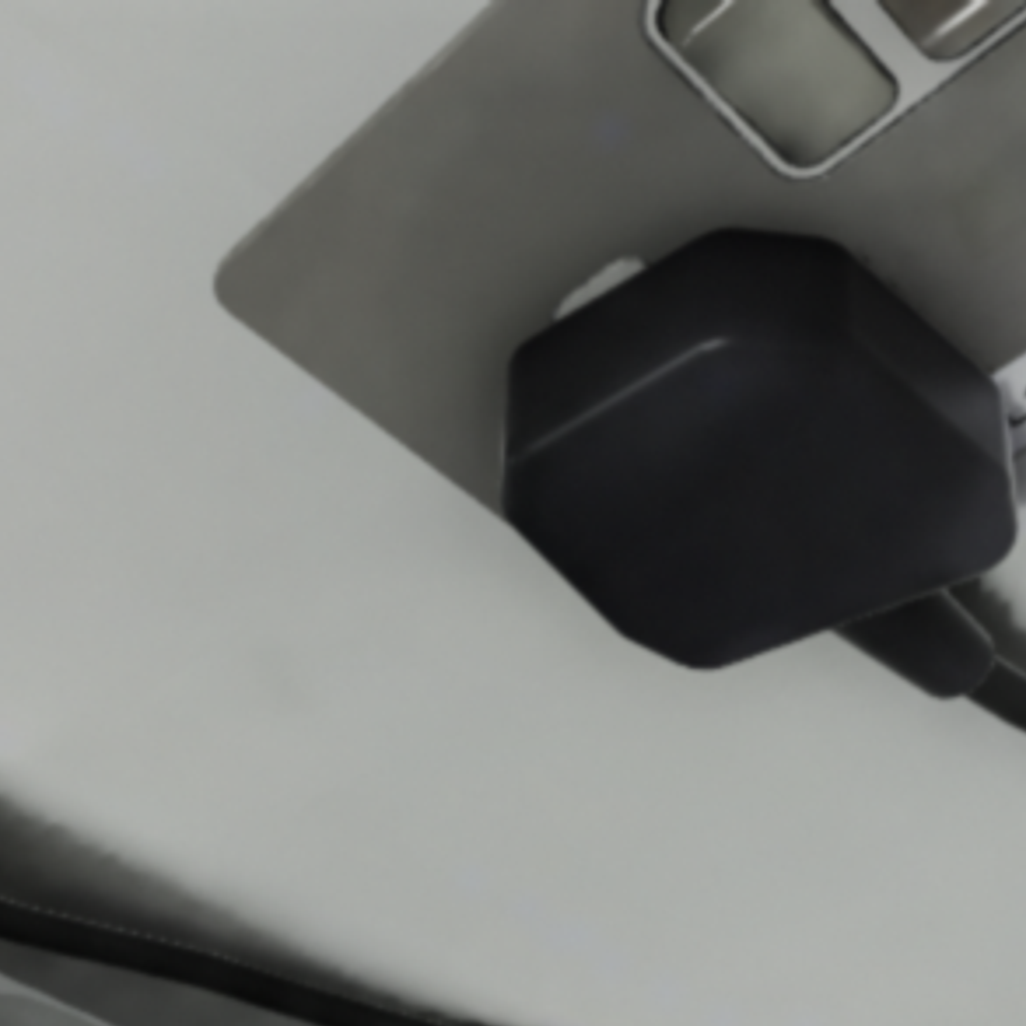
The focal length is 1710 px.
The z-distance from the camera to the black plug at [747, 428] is 18.4 centimeters.
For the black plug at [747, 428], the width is 5.7 centimeters.
